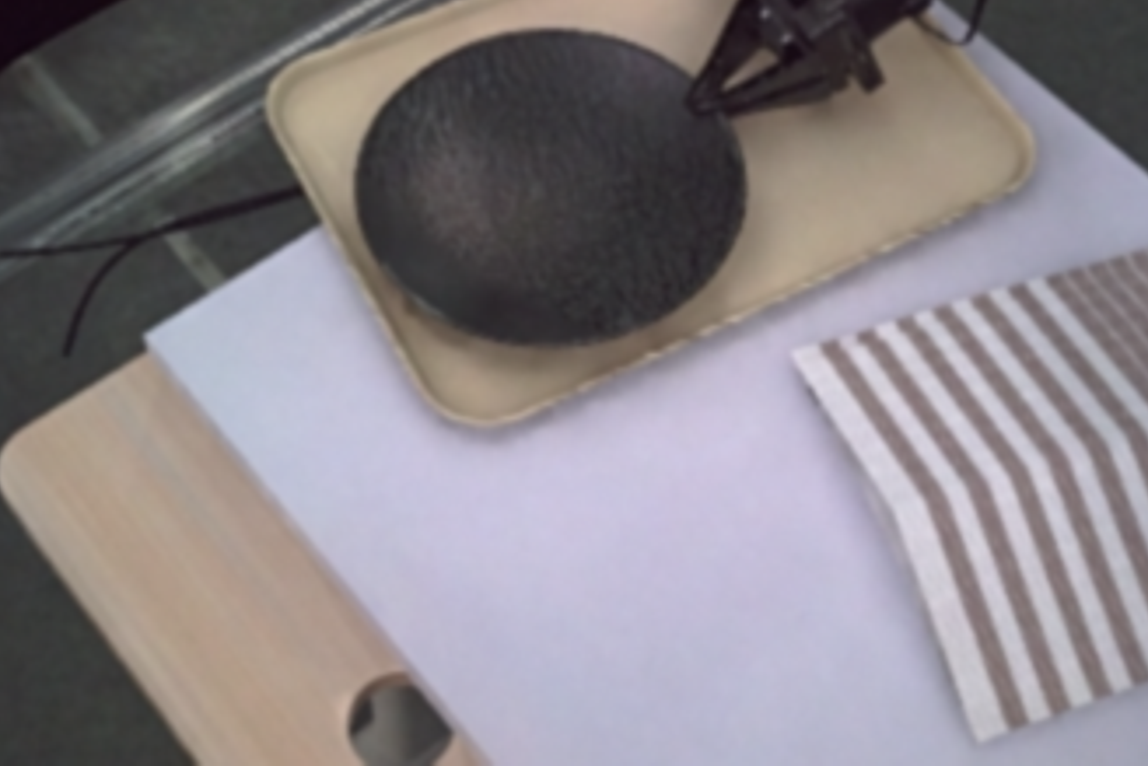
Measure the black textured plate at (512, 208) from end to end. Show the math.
Actual span ~ 20.9 cm
Edges: (354, 188), (748, 188)
Span in the image = 748 - 354 = 394 px
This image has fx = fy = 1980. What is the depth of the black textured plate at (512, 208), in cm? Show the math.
Depth = focal length * actual span / span in the image = 1980 * 20.9 / 394 = 105.0 cm
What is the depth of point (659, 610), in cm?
95.2
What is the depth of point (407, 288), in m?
1.011
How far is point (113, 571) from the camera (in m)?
0.970
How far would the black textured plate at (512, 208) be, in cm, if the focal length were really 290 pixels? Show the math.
Depth = focal length * actual span / span in the image = 290 * 20.9 / 394 = 15.4 cm
